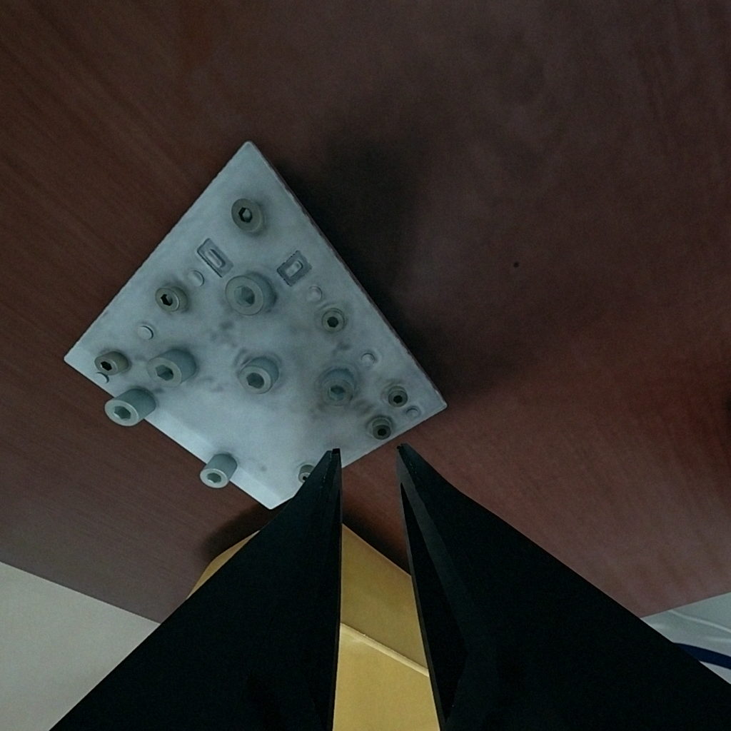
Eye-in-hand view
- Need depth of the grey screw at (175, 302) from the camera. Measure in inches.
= 3.2
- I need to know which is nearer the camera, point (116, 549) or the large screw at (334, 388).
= large screw at (334, 388)
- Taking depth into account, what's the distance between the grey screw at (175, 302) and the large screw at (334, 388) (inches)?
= 2.4
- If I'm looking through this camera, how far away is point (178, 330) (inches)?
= 3.5
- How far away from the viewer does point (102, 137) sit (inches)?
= 3.7
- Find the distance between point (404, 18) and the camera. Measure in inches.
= 3.2
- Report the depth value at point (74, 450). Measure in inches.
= 6.3
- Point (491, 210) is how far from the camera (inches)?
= 4.1
